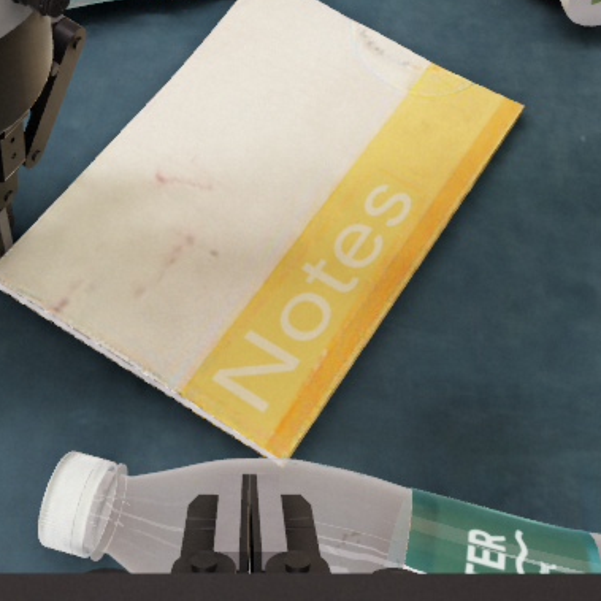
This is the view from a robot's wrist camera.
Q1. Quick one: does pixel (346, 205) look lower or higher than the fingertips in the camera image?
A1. Higher.

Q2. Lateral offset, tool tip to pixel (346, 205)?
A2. 4.3 centimetres to the right.

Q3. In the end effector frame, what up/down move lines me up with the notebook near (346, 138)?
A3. 6.9 centimetres up.

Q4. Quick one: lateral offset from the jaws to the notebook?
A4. 4.5 centimetres to the right.

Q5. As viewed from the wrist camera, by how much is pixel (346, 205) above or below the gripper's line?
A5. 4.3 centimetres up.

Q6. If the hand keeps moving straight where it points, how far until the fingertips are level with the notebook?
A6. 22.0 centimetres.

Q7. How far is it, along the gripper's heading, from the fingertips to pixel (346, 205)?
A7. 19.4 centimetres.

